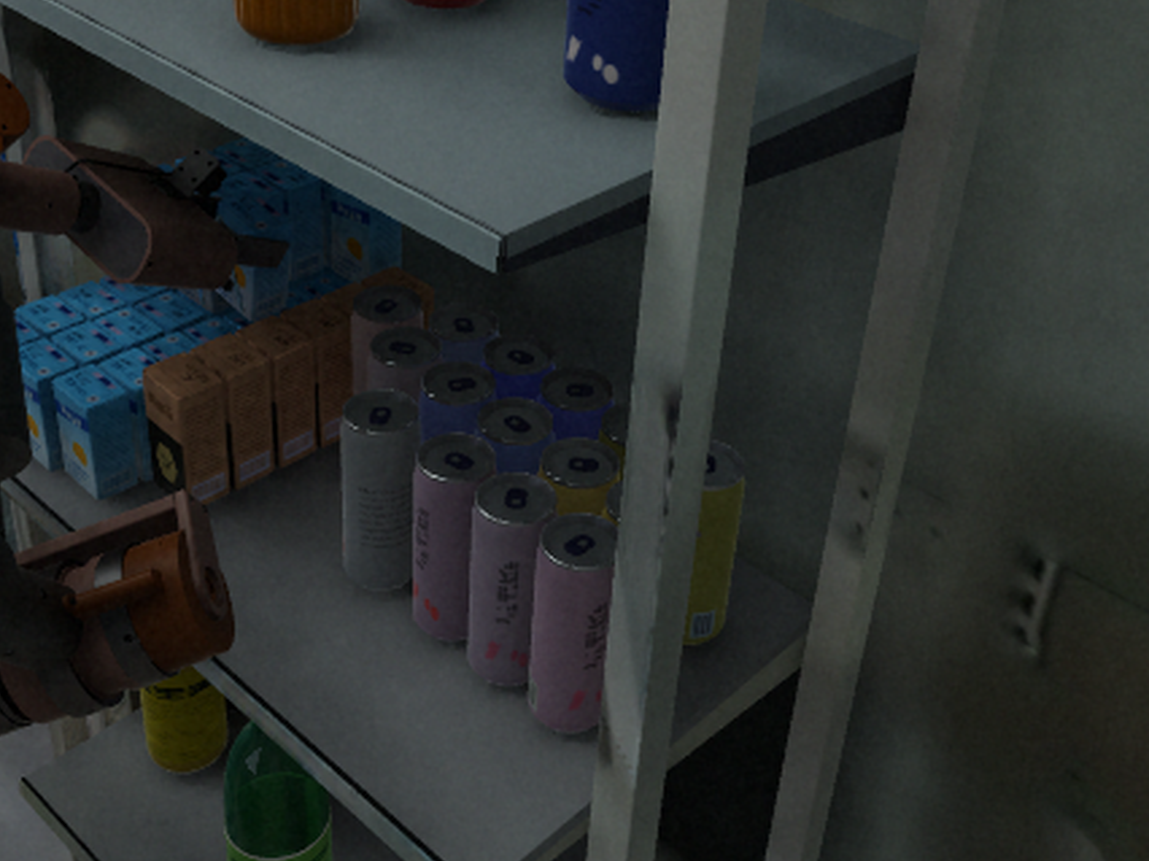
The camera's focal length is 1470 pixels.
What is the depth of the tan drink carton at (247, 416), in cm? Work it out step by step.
Physical size ≈ 11.6 cm
Edge pixels: (222, 335), (265, 474)
Size in the image = √((265 − 222)² + (474 − 335)²) = 145 px
Distance from the camera = focal length × physical size ÷ size in the image = 1470 × 11.6 ÷ 145 = 117.6 cm
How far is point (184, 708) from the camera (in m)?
1.353
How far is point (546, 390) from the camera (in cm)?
103.6
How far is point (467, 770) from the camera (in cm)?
91.3
